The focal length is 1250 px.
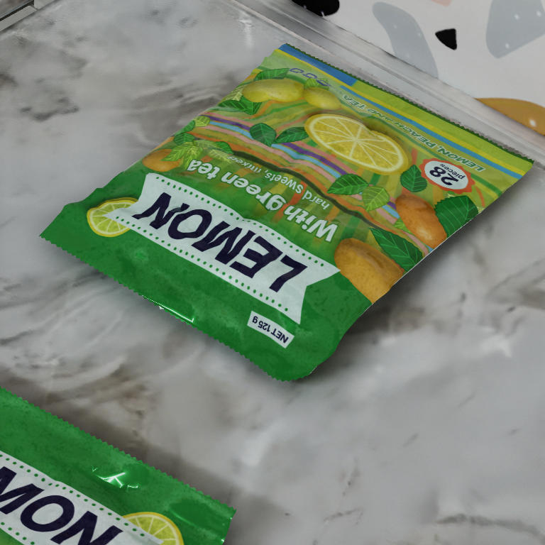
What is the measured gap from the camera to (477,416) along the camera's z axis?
0.45 m

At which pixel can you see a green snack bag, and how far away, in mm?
(206, 232), 478 mm

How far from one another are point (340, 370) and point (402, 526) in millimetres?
69

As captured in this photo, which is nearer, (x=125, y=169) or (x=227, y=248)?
(x=227, y=248)

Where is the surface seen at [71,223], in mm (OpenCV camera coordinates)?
(-80, -19, 495)

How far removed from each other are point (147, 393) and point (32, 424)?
0.05 meters

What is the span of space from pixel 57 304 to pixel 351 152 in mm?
132

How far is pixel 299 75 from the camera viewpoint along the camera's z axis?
551 mm

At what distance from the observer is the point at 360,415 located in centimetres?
44.7

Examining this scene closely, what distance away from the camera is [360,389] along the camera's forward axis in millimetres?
455

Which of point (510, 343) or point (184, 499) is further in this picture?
point (510, 343)

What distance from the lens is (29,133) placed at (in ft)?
1.82

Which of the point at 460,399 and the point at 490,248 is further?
the point at 490,248

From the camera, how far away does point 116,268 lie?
480 millimetres

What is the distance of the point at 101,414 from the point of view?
1.473 ft

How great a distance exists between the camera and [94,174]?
1.759ft

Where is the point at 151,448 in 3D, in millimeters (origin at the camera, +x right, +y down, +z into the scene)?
(-42, 62, 439)

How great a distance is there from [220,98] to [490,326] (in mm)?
174
